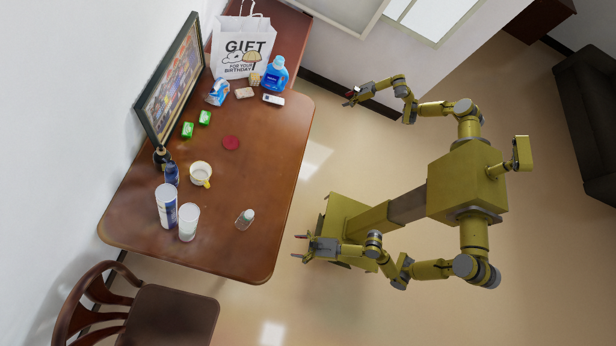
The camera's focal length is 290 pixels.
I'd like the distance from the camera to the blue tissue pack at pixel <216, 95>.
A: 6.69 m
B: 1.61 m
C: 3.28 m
B
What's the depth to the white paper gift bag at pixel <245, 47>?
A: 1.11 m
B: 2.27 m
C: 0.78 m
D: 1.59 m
D
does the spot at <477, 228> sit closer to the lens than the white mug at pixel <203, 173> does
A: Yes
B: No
A
